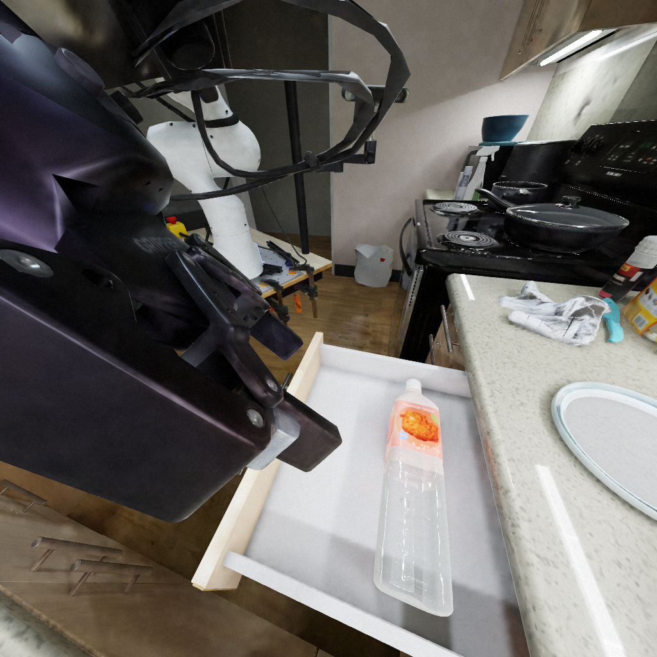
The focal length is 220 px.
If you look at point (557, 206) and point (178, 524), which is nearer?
point (557, 206)

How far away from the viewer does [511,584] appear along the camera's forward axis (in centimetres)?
27.9

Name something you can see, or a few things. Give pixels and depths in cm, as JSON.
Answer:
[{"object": "basin", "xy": [496, 126], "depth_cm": 126.1}, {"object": "bottle", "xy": [421, 486], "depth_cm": 29.4}, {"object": "spice grinder jar", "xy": [618, 290], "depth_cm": 51.2}, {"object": "glass lid", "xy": [579, 216], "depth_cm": 57.7}, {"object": "cabinet door", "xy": [561, 22], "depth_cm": 82.7}, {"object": "grey towel", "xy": [576, 321], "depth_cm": 43.0}]

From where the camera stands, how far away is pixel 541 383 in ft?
1.18

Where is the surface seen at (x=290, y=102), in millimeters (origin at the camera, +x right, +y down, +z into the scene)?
(-113, -669, 650)

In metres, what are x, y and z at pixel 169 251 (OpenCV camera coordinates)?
(-0.066, -0.032, 0.092)

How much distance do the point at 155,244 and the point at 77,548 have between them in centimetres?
66.1

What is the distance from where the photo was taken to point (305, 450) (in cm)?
8.8

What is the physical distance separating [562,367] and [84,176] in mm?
584

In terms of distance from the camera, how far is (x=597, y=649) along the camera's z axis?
172 mm

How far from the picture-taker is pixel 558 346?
16.55 inches

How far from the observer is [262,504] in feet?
1.11

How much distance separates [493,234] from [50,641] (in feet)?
3.81

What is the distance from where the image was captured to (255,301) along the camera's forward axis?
0.474 feet

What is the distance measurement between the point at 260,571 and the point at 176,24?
412mm

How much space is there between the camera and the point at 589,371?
0.38 meters

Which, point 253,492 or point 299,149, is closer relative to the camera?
point 253,492

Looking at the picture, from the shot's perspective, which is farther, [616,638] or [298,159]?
[298,159]
